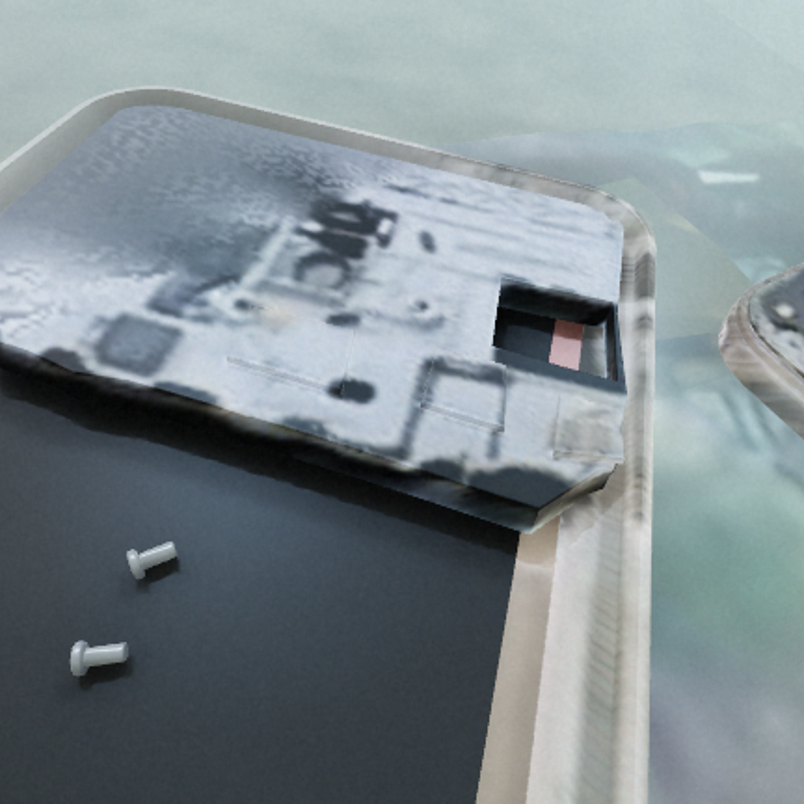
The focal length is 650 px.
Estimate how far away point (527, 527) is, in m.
0.061
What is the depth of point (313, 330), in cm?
6.7
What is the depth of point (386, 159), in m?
0.092
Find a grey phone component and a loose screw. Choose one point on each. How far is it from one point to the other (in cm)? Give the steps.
Grey phone component: at (397, 382), depth ≈ 6.5 cm
Loose screw: at (112, 652), depth ≈ 4.9 cm
Difference across the image ≈ 2.9 cm
Depth difference = 6.5 − 4.9 = 1.6 cm
Straight-line distance = √(difference across the image² + depth difference²) = √(2.9² + 1.6²) = 3.3 cm
